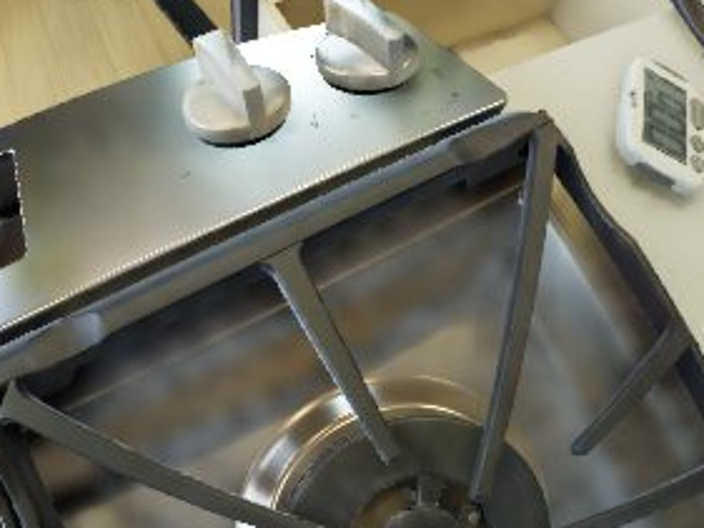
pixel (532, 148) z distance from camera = 23.3cm.
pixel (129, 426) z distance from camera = 21.9cm.
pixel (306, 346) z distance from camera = 24.6cm.
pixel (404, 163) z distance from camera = 22.1cm.
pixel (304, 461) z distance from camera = 23.5cm.
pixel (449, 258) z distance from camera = 26.3cm.
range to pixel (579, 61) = 31.6cm.
